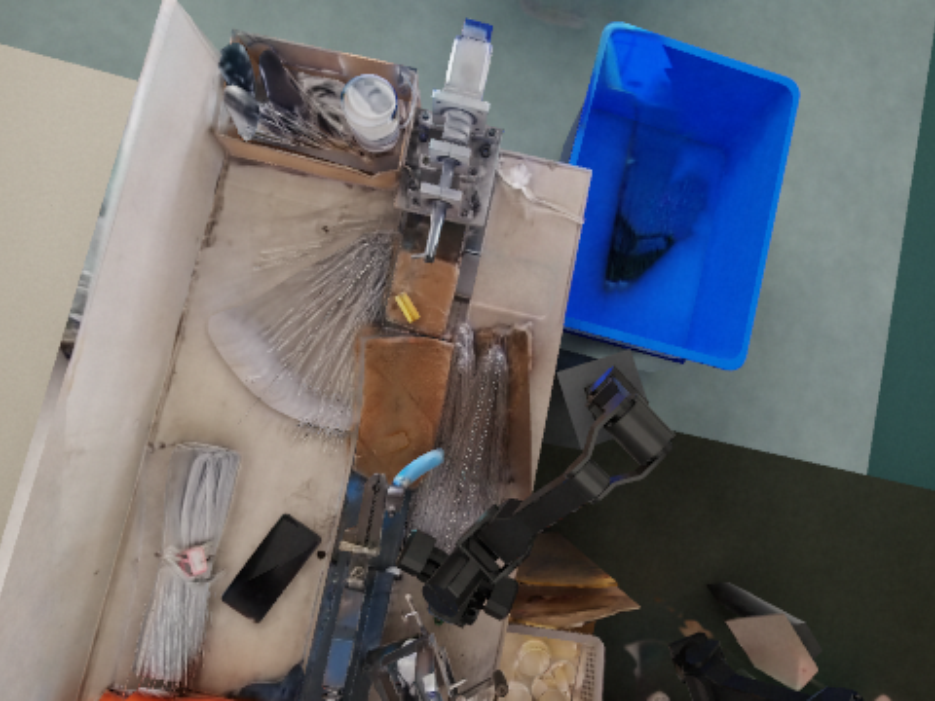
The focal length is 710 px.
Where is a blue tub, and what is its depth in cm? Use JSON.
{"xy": [686, 271], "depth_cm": 171.3}
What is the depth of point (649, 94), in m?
1.621
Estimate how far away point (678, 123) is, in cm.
170.4
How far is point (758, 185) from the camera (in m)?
1.539
